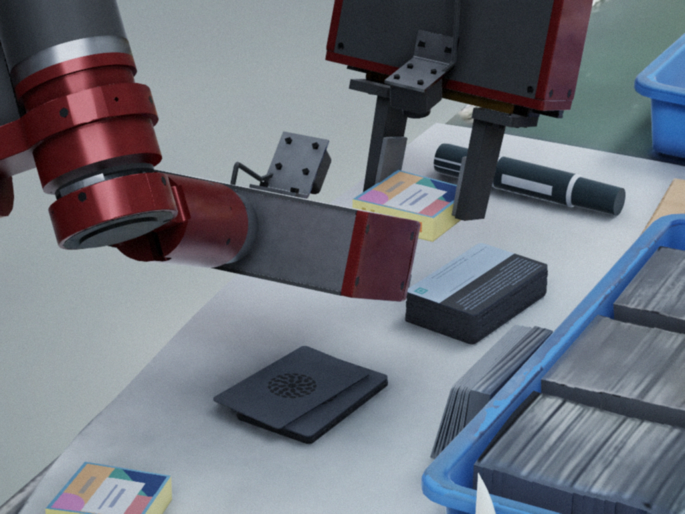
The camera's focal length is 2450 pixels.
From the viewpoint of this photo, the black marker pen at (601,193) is 1.69 meters away.
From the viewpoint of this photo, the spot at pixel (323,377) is 1.48 meters away.
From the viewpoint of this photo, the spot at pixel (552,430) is 1.33 meters away.
